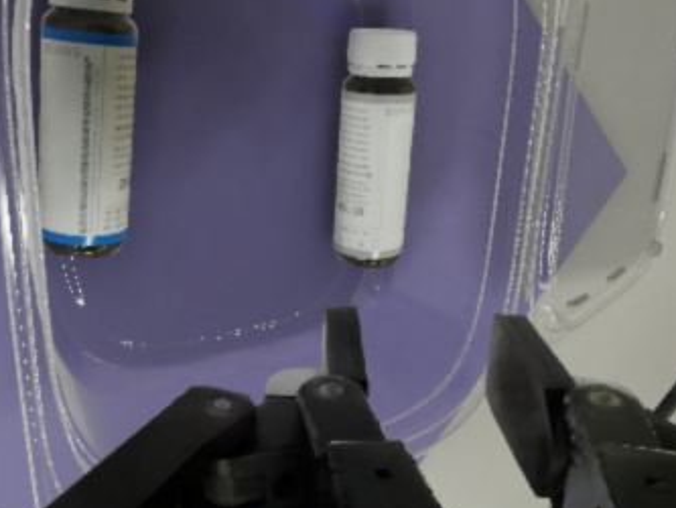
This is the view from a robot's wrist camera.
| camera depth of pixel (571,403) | 12.8 cm |
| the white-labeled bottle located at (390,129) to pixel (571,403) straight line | 13.0 cm |
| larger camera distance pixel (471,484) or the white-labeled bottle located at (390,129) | Pixel (471,484) |
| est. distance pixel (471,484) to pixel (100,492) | 30.5 cm |
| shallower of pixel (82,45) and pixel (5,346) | Pixel (82,45) |
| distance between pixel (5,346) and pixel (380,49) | 14.6 cm |
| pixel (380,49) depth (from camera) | 23.0 cm |
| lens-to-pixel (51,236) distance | 19.2 cm |
